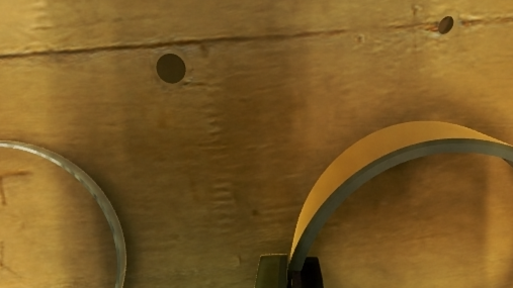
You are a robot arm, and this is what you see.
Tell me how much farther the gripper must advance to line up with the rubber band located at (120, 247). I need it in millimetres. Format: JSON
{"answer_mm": 24}
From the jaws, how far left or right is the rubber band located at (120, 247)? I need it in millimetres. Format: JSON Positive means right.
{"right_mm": -57}
